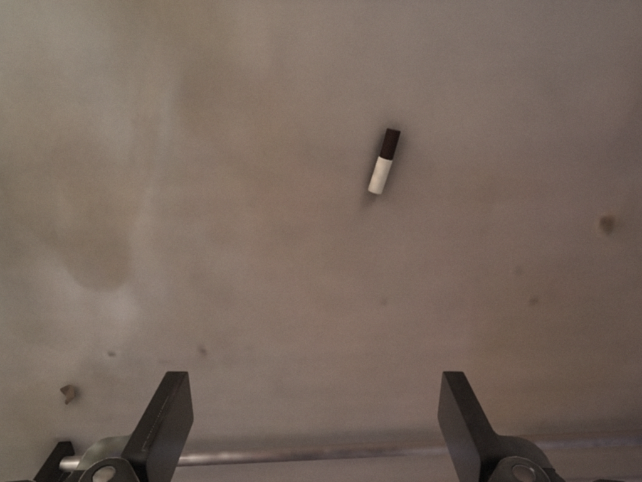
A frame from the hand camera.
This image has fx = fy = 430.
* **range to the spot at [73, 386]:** 37.2 cm
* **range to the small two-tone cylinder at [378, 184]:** 29.6 cm
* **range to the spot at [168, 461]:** 12.5 cm
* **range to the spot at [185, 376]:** 14.1 cm
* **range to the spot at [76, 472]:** 10.8 cm
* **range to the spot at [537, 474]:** 10.1 cm
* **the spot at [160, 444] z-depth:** 11.9 cm
